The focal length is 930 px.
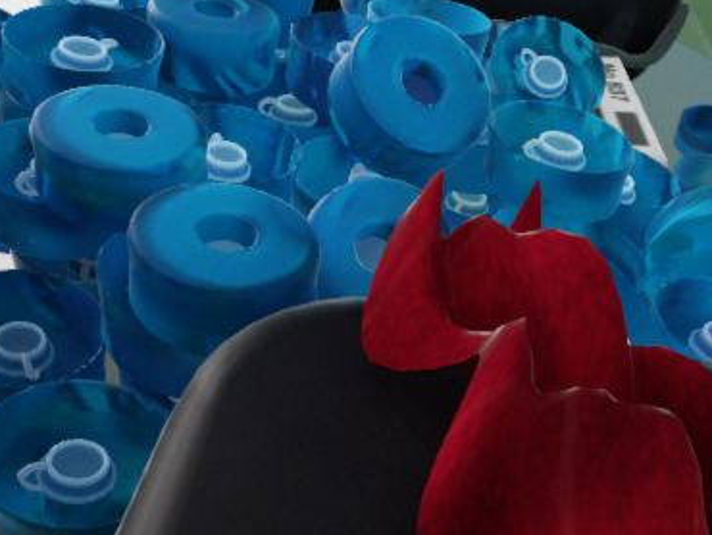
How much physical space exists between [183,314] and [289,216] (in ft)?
0.156

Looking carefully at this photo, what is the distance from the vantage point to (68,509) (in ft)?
0.839

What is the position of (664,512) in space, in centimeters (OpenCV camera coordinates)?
(5.4, 4.3, 16.0)

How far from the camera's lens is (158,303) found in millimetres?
253

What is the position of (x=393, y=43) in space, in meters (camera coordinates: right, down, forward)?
(0.014, -0.081, 0.346)

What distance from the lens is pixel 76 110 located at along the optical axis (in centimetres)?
30.2

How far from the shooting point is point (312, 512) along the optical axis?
0.622 ft

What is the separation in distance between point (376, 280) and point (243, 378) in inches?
1.55

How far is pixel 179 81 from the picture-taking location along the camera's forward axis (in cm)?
38.0

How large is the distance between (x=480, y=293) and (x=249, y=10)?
0.228m

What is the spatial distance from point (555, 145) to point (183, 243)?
177 millimetres

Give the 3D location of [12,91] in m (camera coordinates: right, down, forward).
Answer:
(-0.124, -0.063, 0.340)

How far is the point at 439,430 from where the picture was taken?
0.213 metres

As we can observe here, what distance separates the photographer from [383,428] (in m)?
0.212

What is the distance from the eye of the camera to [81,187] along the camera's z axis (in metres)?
0.286

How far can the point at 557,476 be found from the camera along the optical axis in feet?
0.555

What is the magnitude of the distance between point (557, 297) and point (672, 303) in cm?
16.5

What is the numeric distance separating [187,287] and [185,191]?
43 mm
